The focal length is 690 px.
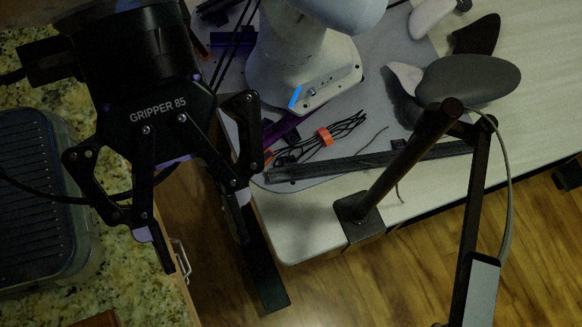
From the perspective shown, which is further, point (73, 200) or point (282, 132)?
point (282, 132)

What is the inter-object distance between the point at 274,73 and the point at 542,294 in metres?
1.405

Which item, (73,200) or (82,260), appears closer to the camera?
(73,200)

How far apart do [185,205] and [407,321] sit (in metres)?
0.765

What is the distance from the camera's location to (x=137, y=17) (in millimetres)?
427

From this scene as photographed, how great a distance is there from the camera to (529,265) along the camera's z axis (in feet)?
7.222

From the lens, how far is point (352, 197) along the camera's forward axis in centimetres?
127.2

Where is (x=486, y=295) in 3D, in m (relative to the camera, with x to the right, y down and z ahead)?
(0.198, 0.134, 0.696)

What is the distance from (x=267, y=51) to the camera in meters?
1.142

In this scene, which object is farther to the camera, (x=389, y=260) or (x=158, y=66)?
(x=389, y=260)

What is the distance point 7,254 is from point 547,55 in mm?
1099

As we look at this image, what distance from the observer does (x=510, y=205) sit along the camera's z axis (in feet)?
2.533

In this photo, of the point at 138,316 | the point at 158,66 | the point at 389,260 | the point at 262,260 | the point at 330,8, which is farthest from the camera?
the point at 389,260

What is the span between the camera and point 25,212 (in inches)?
42.69

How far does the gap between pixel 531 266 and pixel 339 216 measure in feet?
3.892

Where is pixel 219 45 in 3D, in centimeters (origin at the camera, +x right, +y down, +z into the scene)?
(-13.7, -22.7, 132.0)

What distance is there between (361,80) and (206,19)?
327 millimetres

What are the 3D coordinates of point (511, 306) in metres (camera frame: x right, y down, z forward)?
(0.686, 0.445, 2.149)

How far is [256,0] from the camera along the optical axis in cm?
102.2

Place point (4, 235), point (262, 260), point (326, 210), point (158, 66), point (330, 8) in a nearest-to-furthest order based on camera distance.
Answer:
1. point (158, 66)
2. point (330, 8)
3. point (4, 235)
4. point (326, 210)
5. point (262, 260)

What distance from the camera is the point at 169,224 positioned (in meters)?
2.103

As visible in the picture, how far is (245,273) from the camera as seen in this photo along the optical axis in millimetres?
2082

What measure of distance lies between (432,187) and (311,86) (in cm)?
30.1
